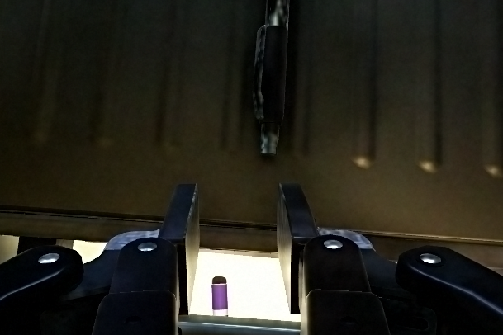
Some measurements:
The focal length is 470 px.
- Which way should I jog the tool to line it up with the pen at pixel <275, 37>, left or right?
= right
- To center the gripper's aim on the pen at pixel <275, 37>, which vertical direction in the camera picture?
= up
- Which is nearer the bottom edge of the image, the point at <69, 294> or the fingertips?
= the point at <69, 294>
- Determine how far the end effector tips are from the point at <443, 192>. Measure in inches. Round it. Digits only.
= 4
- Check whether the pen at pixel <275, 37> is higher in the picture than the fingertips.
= yes
